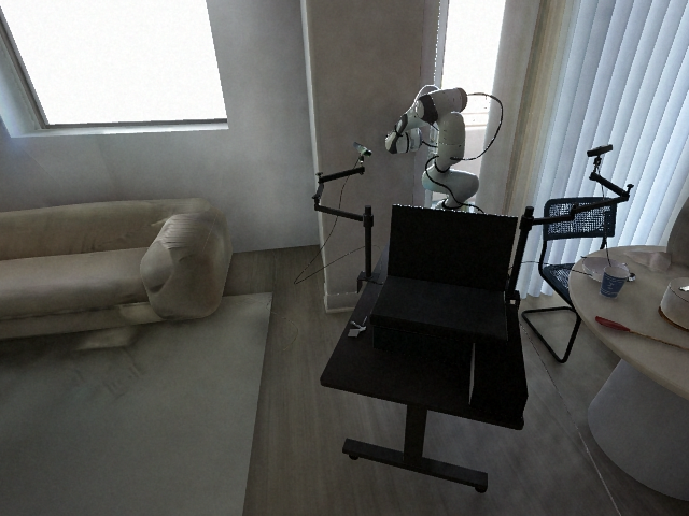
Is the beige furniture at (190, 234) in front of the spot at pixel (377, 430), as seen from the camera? No
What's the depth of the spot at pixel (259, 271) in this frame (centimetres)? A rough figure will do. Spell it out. Three hundred twenty-one centimetres
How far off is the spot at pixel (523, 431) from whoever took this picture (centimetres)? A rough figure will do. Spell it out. One hundred seventy-five centimetres
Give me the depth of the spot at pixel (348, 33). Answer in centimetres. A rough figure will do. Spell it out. One hundred eighty-four centimetres
